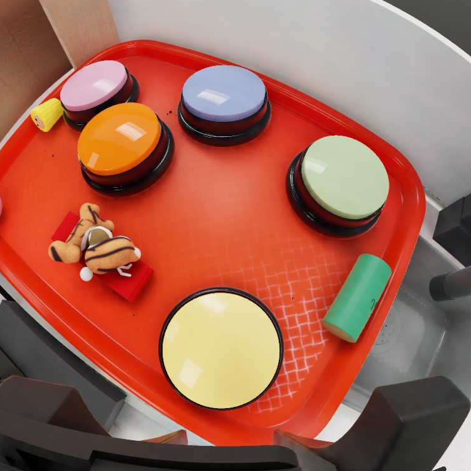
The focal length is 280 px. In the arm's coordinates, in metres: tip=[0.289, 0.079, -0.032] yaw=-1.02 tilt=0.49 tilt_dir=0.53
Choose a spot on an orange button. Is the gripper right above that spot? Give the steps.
Orange button: at (122, 134)
Spot straight below the gripper: (229, 411)
Gap right in the picture ≈ -0.081 m
Gap up in the picture ≈ 0.202 m
Picture right, in the arm's axes = (cos(yaw), sin(yaw)) = (cos(-1.02), sin(-1.02)) = (0.523, -0.852)
Picture up, in the arm's axes = (-sin(yaw), cos(yaw)) = (0.852, 0.523)
Move = gap right × picture right + gap up × picture up = -0.081 × (0.523, -0.852) + 0.202 × (0.852, 0.523) = (0.130, 0.175) m
Target = tip + move = (0.289, 0.079) + (0.130, 0.175) = (0.419, 0.254) m
Length of the move = √(0.130² + 0.175²) = 0.218 m
Lined up (within 0.02 m)? 0.218 ≥ 0.02, so no
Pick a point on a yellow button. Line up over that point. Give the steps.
Yellow button: at (208, 370)
Spot straight below the gripper: (229, 411)
Gap right in the picture ≈ -0.012 m
Gap up in the picture ≈ 0.038 m
Picture right, in the arm's axes = (cos(yaw), sin(yaw)) = (cos(-1.02), sin(-1.02)) = (0.523, -0.852)
Picture up, in the arm's axes = (-sin(yaw), cos(yaw)) = (0.852, 0.523)
Move = gap right × picture right + gap up × picture up = -0.012 × (0.523, -0.852) + 0.038 × (0.852, 0.523) = (0.026, 0.030) m
Target = tip + move = (0.289, 0.079) + (0.026, 0.030) = (0.315, 0.109) m
Length of the move = √(0.026² + 0.030²) = 0.040 m
Lined up already (within 0.02 m)? 0.040 ≥ 0.02, so no
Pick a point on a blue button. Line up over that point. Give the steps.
Blue button: at (214, 108)
Spot straight below the gripper: (229, 411)
Gap right in the picture ≈ -0.011 m
Gap up in the picture ≈ 0.226 m
Picture right, in the arm's axes = (cos(yaw), sin(yaw)) = (cos(-1.02), sin(-1.02)) = (0.523, -0.852)
Picture up, in the arm's axes = (-sin(yaw), cos(yaw)) = (0.852, 0.523)
Move = gap right × picture right + gap up × picture up = -0.011 × (0.523, -0.852) + 0.226 × (0.852, 0.523) = (0.187, 0.128) m
Target = tip + move = (0.289, 0.079) + (0.187, 0.128) = (0.476, 0.207) m
Length of the move = √(0.187² + 0.128²) = 0.227 m
Lined up already (within 0.02 m)? 0.227 ≥ 0.02, so no
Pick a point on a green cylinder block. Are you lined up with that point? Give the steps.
Green cylinder block: at (354, 313)
Spot straight below the gripper: (229, 411)
Gap right in the picture ≈ 0.084 m
Gap up in the picture ≈ 0.069 m
Picture right, in the arm's axes = (cos(yaw), sin(yaw)) = (cos(-1.02), sin(-1.02)) = (0.523, -0.852)
Picture up, in the arm's axes = (-sin(yaw), cos(yaw)) = (0.852, 0.523)
Move = gap right × picture right + gap up × picture up = 0.084 × (0.523, -0.852) + 0.069 × (0.852, 0.523) = (0.103, -0.035) m
Target = tip + move = (0.289, 0.079) + (0.103, -0.035) = (0.392, 0.044) m
Length of the move = √(0.103² + (-0.035)²) = 0.109 m
Lined up (within 0.02 m)? 0.109 ≥ 0.02, so no
